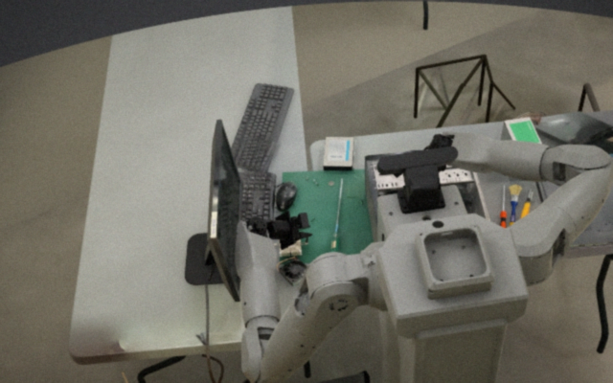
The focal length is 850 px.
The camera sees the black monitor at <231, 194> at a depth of 2.6 metres.
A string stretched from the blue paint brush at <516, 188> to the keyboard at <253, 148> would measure 0.9 metres.
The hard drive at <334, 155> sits 3.0 metres from the camera.
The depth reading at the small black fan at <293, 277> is 2.6 metres.
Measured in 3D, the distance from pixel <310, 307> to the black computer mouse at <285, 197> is 1.0 metres.
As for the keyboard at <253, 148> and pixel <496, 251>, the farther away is the keyboard at <253, 148>.
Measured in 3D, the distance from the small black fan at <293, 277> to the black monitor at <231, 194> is 0.3 metres.
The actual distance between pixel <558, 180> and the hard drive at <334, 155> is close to 0.9 metres.
